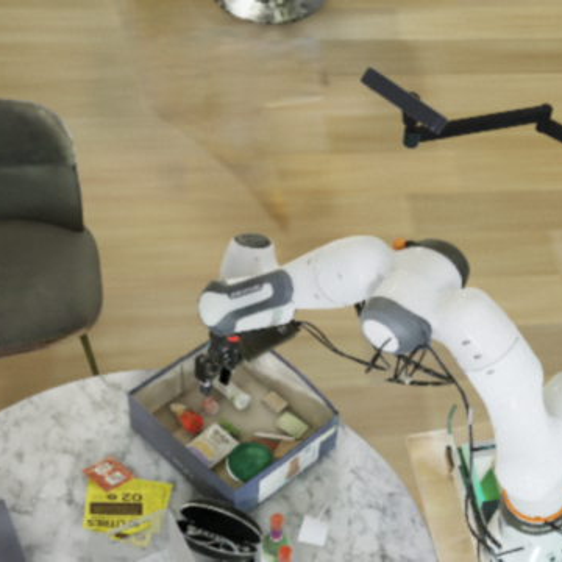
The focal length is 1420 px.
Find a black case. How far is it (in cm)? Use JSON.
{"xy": [195, 509], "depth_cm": 268.0}
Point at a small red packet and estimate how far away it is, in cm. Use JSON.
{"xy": [111, 467], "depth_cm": 273.3}
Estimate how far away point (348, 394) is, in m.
3.82
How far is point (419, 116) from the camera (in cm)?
240.7
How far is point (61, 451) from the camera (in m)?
2.75
